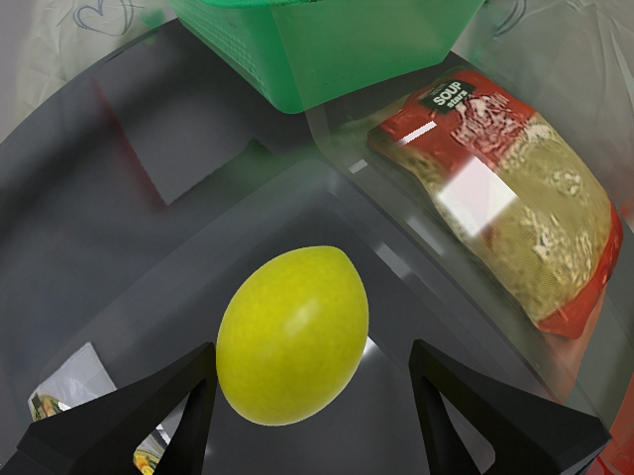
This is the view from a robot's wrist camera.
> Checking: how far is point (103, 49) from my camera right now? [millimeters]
Maybe 267 millimeters.
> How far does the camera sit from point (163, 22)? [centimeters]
It's about 30.2 centimeters away.
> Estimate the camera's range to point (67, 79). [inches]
Approximately 10.1 inches.
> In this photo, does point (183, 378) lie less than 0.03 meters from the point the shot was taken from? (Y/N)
N
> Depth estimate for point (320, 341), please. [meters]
Point (320, 341) sits about 0.079 meters away.
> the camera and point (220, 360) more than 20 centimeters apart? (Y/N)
N
